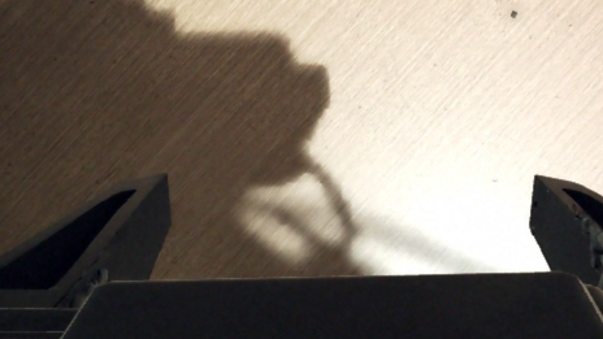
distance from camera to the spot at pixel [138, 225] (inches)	4.7
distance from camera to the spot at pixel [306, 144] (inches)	11.3
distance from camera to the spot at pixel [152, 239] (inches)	5.1
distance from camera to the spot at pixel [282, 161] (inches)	11.3
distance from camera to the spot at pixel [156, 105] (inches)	11.3
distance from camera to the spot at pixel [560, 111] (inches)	11.3
